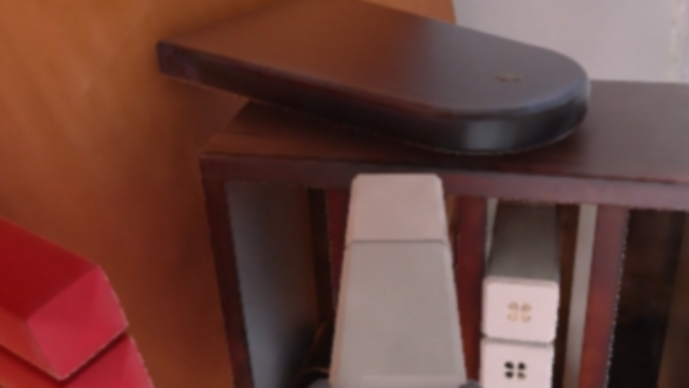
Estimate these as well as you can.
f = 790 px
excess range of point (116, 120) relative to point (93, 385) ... 79 mm
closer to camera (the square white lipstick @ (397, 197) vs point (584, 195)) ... the square white lipstick @ (397, 197)
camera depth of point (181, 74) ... 275 mm
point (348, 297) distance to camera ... 141 mm
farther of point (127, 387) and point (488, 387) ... point (488, 387)
